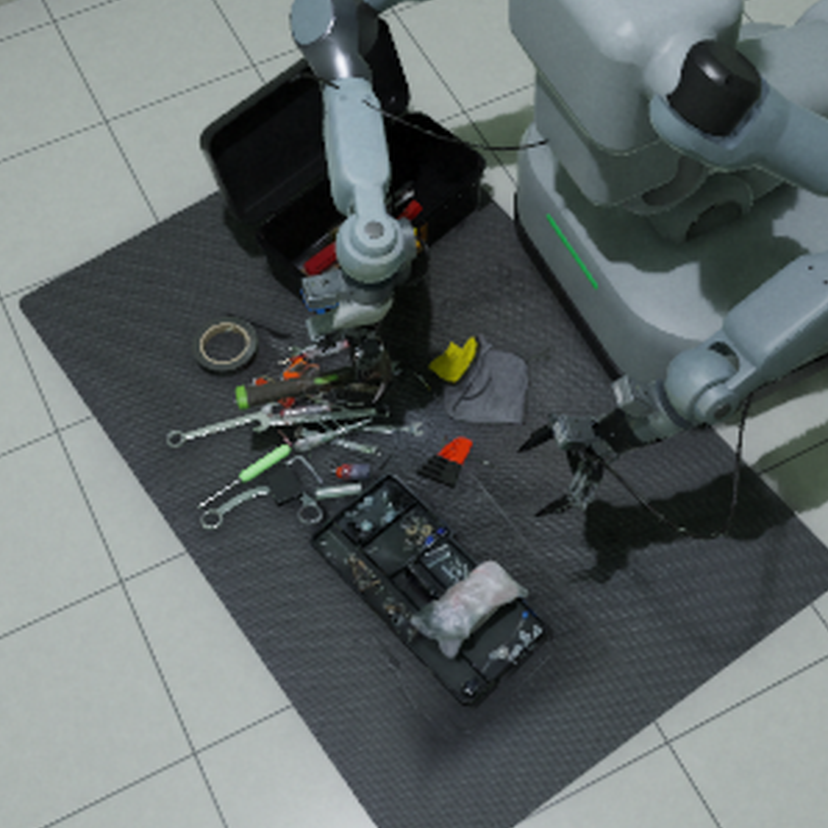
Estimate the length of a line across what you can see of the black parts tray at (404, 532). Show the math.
Actual span: about 16.8 cm
Edge pixels: (387, 624), (465, 550)
Apparent span = sqrt((465 - 387)^2 + (624 - 550)^2) = 108 px
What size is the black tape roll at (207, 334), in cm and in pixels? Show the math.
Actual span: about 11.0 cm
Edge pixels: (191, 347), (257, 347)
Apparent span = 257 - 191 = 66 px
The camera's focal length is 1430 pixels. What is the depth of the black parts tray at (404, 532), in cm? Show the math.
Distance from the camera = focal length * actual span / apparent span = 1430 * 16.8 / 108 = 222.4 cm
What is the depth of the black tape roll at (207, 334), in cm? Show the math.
Distance from the camera = focal length * actual span / apparent span = 1430 * 11.0 / 66 = 238.3 cm
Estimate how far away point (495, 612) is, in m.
2.125
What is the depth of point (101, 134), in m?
2.655
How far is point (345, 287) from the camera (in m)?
1.971
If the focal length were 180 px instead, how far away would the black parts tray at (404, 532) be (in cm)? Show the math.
Distance from the camera = focal length * actual span / apparent span = 180 * 16.8 / 108 = 28.0 cm
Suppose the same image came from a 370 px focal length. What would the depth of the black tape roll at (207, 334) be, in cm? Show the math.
Distance from the camera = focal length * actual span / apparent span = 370 * 11.0 / 66 = 61.7 cm
